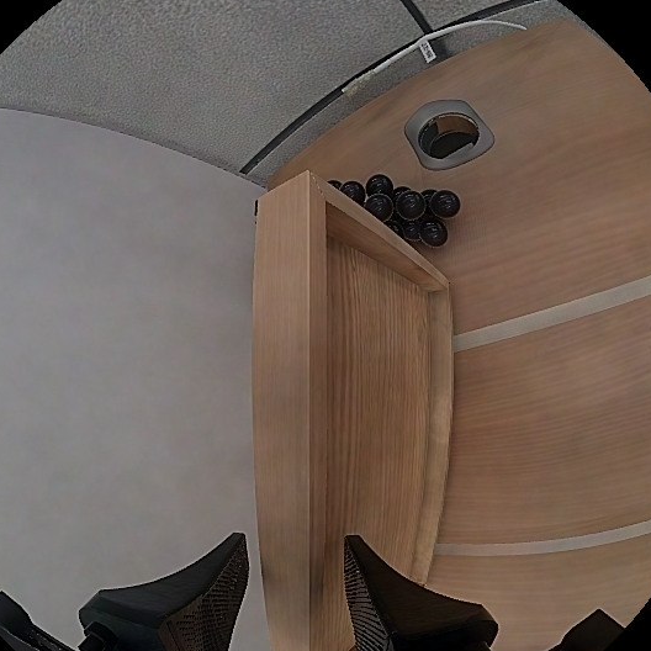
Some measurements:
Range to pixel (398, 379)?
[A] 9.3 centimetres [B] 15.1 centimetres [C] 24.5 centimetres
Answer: [B]
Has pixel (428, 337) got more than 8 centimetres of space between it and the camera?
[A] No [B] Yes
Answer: [B]
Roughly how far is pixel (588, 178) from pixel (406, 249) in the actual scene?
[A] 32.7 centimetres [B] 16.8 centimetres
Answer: [B]
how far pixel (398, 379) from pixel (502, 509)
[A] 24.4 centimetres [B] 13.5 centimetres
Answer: [B]
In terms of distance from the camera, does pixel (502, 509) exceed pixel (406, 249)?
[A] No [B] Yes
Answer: [B]
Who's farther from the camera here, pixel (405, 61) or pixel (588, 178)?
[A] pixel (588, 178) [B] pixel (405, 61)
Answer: [B]
